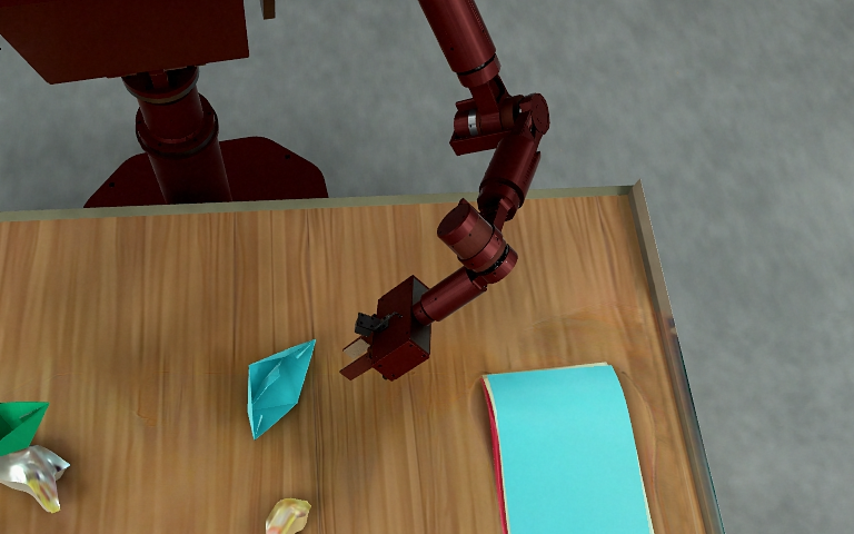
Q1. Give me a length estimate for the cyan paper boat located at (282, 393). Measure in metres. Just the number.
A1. 0.15

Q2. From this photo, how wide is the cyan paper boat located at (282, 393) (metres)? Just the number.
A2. 0.09

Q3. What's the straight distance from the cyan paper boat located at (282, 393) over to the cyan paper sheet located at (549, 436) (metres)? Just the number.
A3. 0.43

